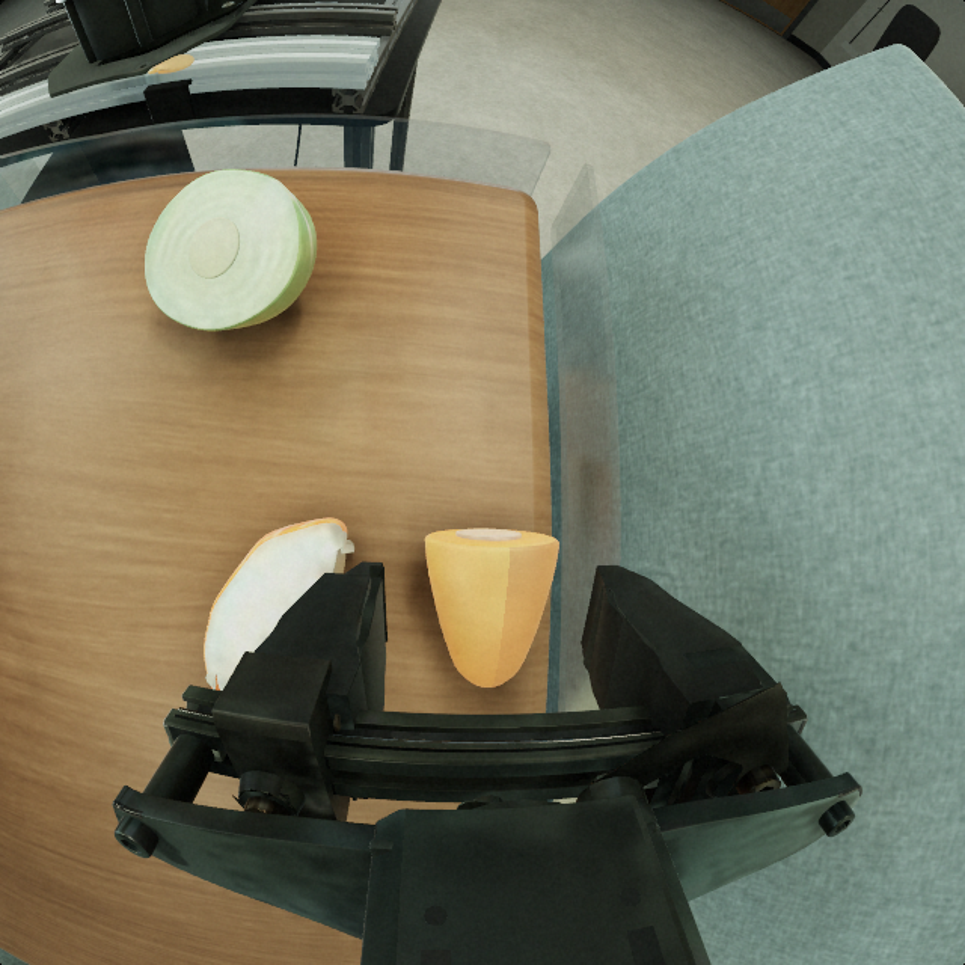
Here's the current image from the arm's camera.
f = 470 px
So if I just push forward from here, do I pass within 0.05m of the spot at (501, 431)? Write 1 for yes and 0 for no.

1

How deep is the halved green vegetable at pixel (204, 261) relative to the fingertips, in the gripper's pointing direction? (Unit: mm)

The halved green vegetable at pixel (204, 261): 35mm.

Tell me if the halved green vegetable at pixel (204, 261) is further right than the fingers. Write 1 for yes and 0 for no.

0

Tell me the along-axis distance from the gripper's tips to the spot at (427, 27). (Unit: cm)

Close to 24.1cm.

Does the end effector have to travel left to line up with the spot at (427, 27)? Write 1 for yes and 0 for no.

1

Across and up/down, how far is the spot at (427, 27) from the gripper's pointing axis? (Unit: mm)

It's 45mm to the left and 336mm up.

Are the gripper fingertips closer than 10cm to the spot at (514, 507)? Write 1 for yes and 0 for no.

1

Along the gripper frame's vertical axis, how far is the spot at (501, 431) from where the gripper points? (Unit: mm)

Go 28mm up.

